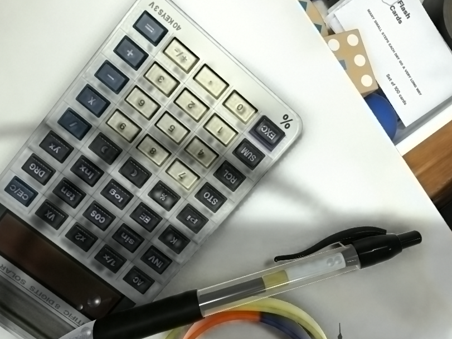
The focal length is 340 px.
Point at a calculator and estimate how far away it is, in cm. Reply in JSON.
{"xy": [127, 199], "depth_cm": 12.1}
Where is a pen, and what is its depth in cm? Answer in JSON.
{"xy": [374, 247], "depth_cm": 12.8}
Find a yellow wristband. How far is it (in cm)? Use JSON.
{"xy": [279, 305], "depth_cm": 13.3}
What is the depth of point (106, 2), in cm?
12.2
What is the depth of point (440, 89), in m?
0.33
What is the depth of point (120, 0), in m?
0.12
